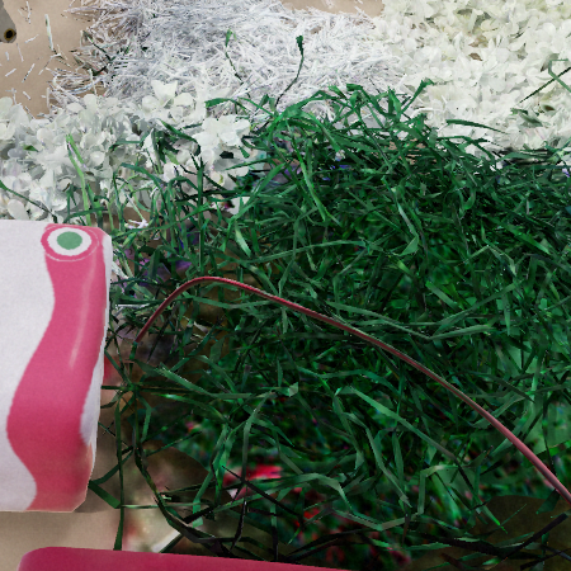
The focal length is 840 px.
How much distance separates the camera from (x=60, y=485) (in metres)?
0.290

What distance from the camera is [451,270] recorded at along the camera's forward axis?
0.400 m

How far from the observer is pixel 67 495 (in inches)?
11.60

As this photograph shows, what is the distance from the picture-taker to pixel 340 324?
13.13 inches

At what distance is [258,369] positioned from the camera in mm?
359

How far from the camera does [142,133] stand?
18.57 inches

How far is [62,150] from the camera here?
42.9 centimetres

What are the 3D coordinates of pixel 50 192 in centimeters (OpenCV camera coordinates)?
(-12.3, -4.8, 42.4)

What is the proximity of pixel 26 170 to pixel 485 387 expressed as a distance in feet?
0.835

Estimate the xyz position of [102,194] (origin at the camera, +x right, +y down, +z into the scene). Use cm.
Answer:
(-9.7, -4.8, 43.4)

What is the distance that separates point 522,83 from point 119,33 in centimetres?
28.9

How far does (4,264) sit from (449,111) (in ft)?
1.161

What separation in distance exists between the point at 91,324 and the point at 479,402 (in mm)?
185

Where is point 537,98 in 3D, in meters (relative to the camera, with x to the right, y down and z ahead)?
(0.161, -0.123, 0.560)

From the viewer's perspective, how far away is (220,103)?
0.480 meters

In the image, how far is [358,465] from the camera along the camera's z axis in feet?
1.075
